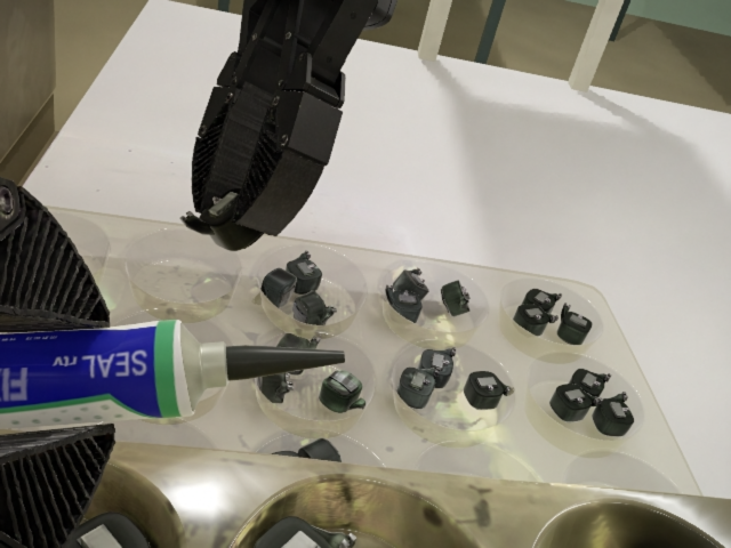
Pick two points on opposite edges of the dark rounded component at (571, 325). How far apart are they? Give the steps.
True size: about 2.9 cm
Edges: (560, 319), (587, 334)
Apparent size = sqrt((587 - 560)^2 + (334 - 319)^2) = 31 px
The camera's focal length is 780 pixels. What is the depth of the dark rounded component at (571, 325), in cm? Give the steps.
Distance = focal length * true size / apparent size = 780 * 2.9 / 31 = 73.0 cm
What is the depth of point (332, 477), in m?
0.321
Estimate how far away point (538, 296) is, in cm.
79.4
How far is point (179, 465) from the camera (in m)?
0.308
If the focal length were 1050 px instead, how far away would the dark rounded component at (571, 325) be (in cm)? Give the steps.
Distance = focal length * true size / apparent size = 1050 * 2.9 / 31 = 98.2 cm
